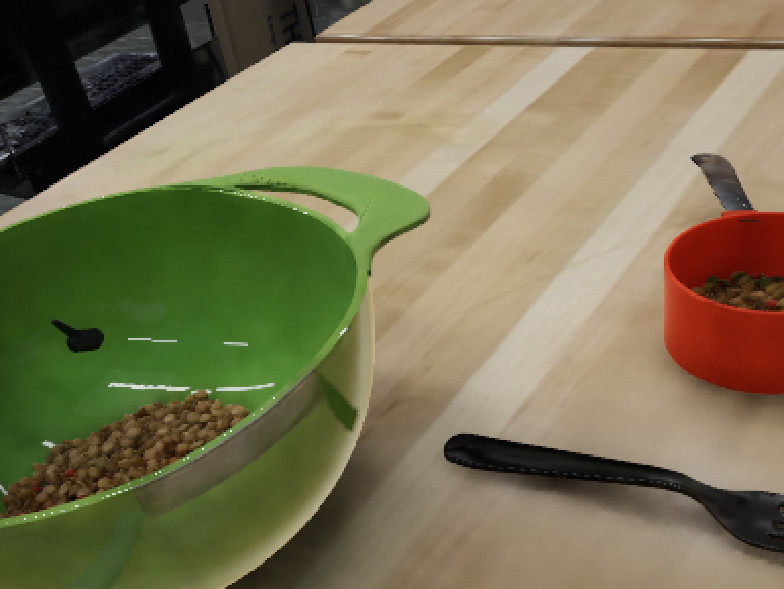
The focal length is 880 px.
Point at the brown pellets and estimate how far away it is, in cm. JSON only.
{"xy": [153, 416], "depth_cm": 36.2}
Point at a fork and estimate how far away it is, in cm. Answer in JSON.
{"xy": [481, 453], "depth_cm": 32.1}
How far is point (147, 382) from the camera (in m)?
0.376
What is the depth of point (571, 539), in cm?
28.7
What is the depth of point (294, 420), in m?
0.234
